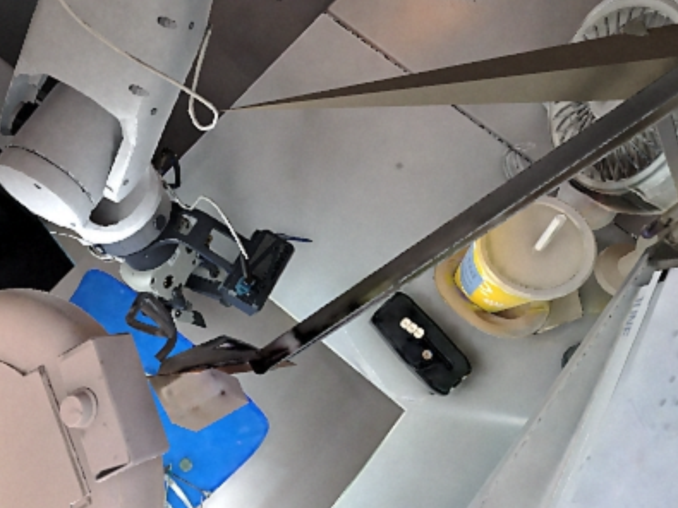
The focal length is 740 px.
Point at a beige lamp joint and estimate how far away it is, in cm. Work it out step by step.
Position in the image: (187, 390)
Endpoints: (164, 408), (226, 373)
Apparent size = √((226 - 164)² + (408 - 373)²) = 71 px
True size ≈ 3.9 cm
Distance from the camera = focal length × true size / apparent size = 740 × 3.9 / 71 = 40.6 cm
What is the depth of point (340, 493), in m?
0.735
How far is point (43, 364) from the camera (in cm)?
41.7
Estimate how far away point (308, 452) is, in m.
0.746
